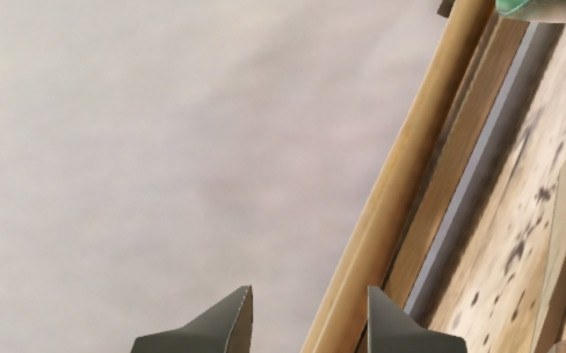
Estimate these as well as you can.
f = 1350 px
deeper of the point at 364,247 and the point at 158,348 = the point at 364,247
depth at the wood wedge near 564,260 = 52.4 cm
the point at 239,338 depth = 18.7 cm
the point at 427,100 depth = 71.8 cm
